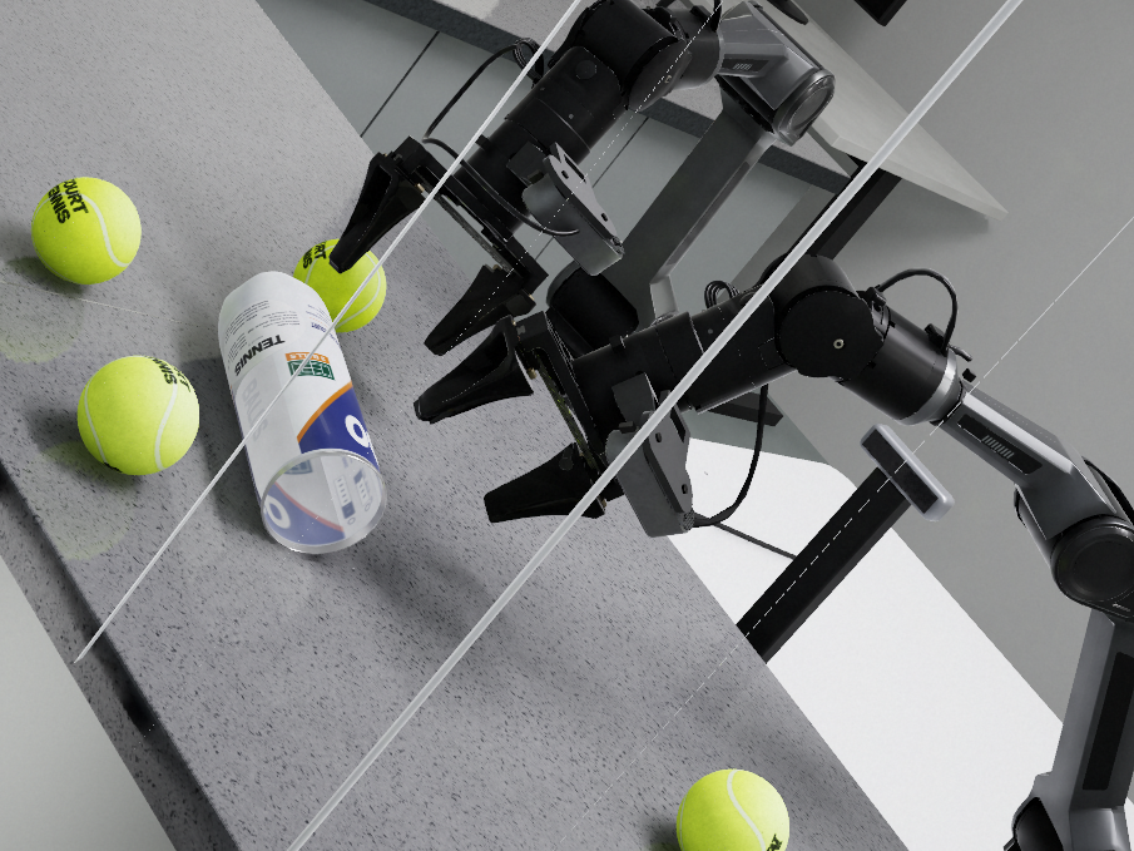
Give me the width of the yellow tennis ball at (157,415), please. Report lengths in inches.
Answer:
2.6 in.
